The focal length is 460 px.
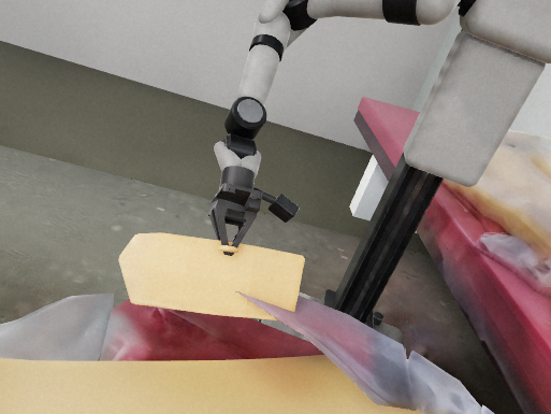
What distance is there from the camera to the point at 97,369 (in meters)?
0.604

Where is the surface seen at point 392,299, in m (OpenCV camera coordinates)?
(0.517, 0.408, 2.017)

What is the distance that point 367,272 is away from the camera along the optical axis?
4.178ft

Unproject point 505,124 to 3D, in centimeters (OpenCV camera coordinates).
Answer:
(46.3, -16.6, 92.9)

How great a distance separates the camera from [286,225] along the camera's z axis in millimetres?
2302

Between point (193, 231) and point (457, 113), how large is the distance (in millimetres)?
1316

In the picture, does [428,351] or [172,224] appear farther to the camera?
[172,224]

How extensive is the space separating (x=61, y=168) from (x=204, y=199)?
65.0 cm

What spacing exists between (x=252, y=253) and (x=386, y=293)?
56.31 inches

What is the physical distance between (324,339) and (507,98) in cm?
59.2

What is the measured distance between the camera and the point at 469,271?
1.189 m

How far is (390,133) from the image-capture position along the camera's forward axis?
1.981 m

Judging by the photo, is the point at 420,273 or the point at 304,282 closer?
the point at 304,282

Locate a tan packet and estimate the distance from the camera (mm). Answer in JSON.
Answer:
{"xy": [155, 258], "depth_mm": 708}

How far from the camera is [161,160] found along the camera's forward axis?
249.1 cm

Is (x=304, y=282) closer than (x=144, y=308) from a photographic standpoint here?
No

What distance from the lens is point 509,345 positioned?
98.9 centimetres

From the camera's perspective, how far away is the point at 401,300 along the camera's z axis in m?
2.031
